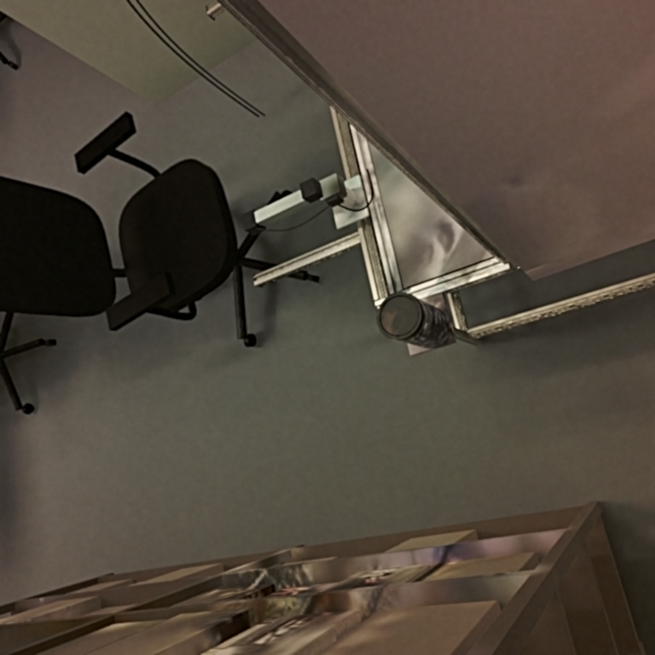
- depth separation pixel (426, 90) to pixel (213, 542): 6.0 ft
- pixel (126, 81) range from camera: 8.6 ft
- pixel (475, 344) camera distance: 6.1 ft
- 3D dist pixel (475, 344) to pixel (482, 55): 4.9 ft
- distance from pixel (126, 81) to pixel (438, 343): 7.2 ft
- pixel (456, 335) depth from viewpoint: 5.4 ft
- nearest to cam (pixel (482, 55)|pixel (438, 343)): pixel (482, 55)
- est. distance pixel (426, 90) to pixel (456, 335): 4.0 ft
